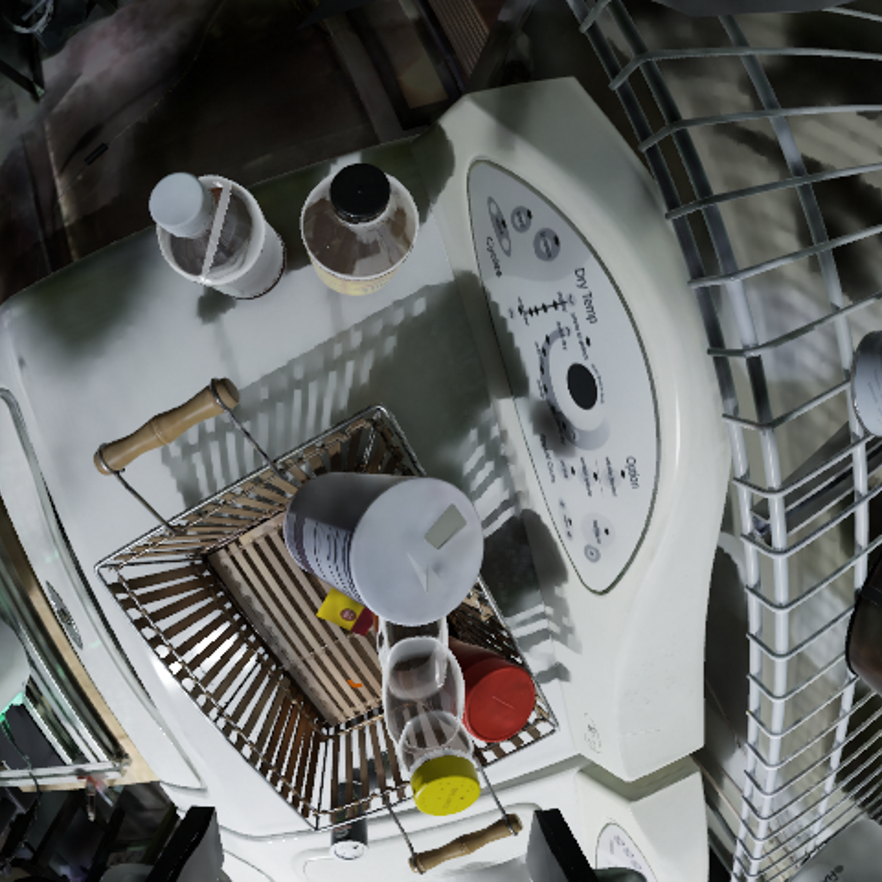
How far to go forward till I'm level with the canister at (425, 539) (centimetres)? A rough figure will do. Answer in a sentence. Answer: The forward distance from the fingertips along the gripper's pointing direction to the canister at (425, 539) is 16 centimetres.
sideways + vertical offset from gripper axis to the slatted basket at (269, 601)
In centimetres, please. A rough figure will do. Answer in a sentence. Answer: Aligning the claw with the slatted basket at (269, 601) in gripper coordinates takes 10 centimetres left and 3 centimetres down.
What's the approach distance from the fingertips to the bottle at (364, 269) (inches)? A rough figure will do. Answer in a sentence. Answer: The axial distance from the jaws to the bottle at (364, 269) is 6 inches.
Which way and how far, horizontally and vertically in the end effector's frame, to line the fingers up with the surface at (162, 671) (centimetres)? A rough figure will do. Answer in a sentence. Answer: The sideways and vertical offset from the gripper's axis to the surface at (162, 671) is 22 centimetres left and 12 centimetres down.
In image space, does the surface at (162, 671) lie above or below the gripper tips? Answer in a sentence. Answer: In the shot, the surface at (162, 671) is above the gripper tips.
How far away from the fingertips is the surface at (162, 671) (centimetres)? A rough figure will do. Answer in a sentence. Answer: The surface at (162, 671) lies roughly 44 centimetres from the fingertips.
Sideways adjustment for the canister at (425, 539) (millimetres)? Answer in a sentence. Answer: The lateral move that lines the hand up with the canister at (425, 539) is 26 millimetres right.
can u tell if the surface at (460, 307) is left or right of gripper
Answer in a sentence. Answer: Aligning the TCP with the surface at (460, 307) requires a shift to the right.
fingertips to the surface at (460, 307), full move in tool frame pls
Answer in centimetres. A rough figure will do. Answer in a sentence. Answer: The TCP reaches the surface at (460, 307) after a tool-frame translation of 7 centimetres right, 22 centimetres up and 30 centimetres forward.
